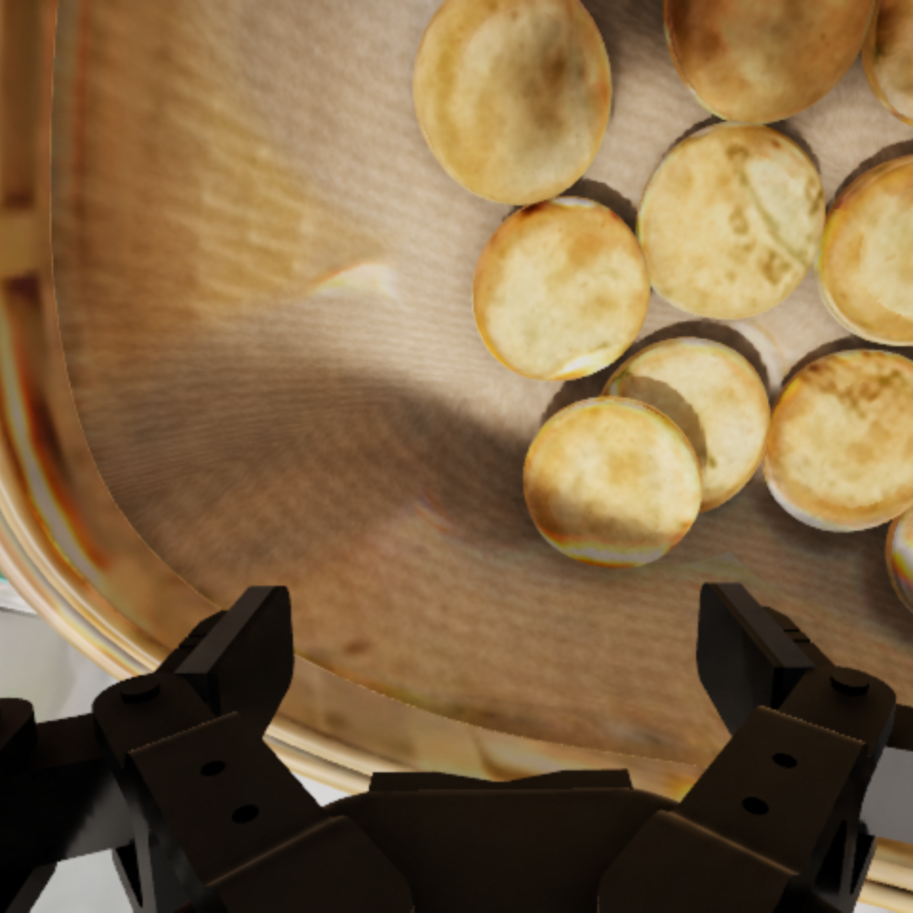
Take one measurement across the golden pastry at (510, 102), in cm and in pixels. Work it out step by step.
Real span ≈ 9.2 cm
Endpoints: (414, 102), (610, 102)
Apparent span = 610 − 414 = 196 px
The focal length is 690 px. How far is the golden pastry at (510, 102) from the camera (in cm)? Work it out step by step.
Distance = focal length × real span / apparent span = 690 × 9.2 / 196 = 32.4 cm
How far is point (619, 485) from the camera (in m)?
0.35
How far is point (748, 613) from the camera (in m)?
0.12
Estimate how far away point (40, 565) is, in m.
0.20
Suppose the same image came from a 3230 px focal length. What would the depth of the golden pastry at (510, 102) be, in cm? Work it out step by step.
Distance = focal length × real span / apparent span = 3230 × 9.2 / 196 = 151.6 cm
